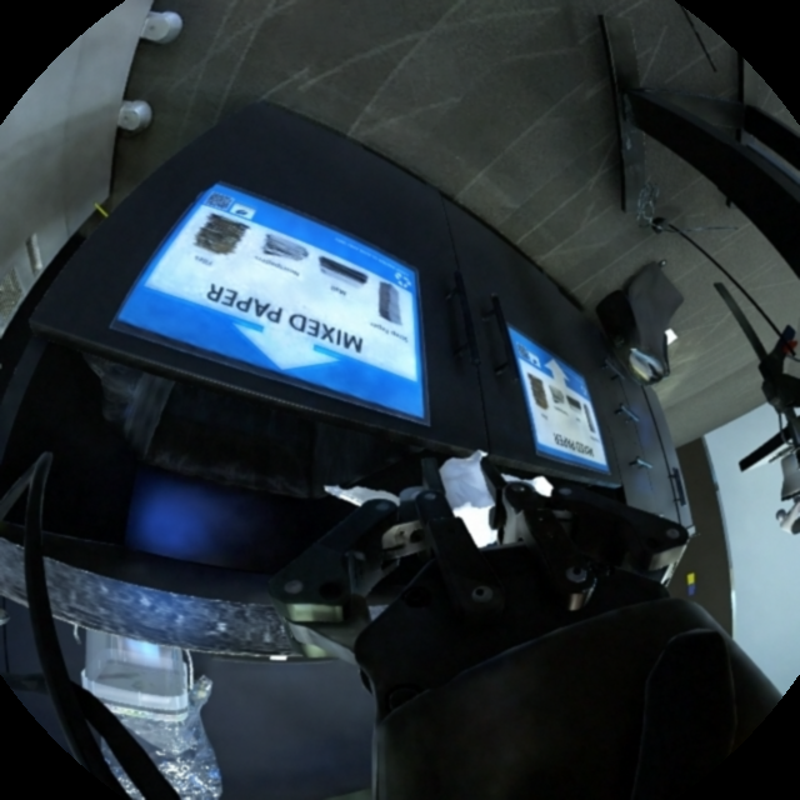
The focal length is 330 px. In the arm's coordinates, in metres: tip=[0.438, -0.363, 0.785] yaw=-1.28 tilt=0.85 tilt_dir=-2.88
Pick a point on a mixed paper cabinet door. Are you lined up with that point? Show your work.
Mixed paper cabinet door: pixel (321, 311)
Spot straight below the gripper: (406, 113)
Error right in the picture ~ -0.097 m
Error up in the picture ~ -0.055 m
Picture right, in the arm's axes = (cos(yaw), sin(yaw)) = (cos(-1.28), sin(-1.28)) = (0.287, -0.958)
Picture up, in the arm's axes = (-sin(yaw), cos(yaw)) = (0.958, 0.287)
Move = error right * picture right + error up * picture up = -0.097 * (0.287, -0.958) + (-0.055) * (0.958, 0.287) = (-0.081, 0.077) m
Goal = tip + move = (0.438, -0.363) + (-0.081, 0.077) = (0.357, -0.286) m
Distance to move = sqrt((-0.081)**2 + 0.077**2) = 0.112 m
Lined up (within 0.02 m)? 0.112 >= 0.02, so no
